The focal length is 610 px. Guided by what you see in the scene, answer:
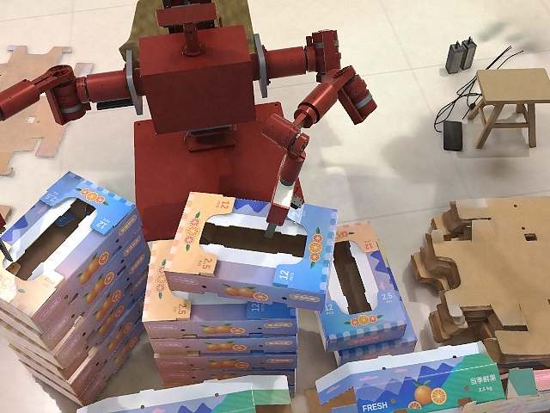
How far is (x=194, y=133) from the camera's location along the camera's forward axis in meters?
2.195

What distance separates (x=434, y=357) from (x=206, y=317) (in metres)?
0.644

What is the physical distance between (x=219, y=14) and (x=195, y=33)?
2.510 feet

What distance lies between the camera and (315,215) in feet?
5.167

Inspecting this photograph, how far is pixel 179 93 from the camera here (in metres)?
1.721

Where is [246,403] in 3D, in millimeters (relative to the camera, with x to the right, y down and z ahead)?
(-77, 525, 1633)

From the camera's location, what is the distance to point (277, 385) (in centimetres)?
169.2

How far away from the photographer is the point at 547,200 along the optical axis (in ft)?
7.069

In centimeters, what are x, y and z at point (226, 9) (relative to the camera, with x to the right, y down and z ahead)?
(-18.9, -76.7, 238.8)

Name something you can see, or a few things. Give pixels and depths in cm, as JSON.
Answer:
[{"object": "stack box", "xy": [115, 342], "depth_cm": 190.3}, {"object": "cardboard", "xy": [514, 276], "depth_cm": 195.7}]

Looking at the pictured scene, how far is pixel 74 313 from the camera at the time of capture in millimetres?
1648

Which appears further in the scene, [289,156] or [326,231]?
[326,231]

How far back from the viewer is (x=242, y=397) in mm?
1645

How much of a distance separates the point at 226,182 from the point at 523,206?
103.8cm

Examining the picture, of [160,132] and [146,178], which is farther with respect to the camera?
[146,178]

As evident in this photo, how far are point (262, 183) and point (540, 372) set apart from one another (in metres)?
1.034

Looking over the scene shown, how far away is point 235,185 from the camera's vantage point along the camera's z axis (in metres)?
2.111

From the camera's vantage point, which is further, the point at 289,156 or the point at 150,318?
the point at 150,318
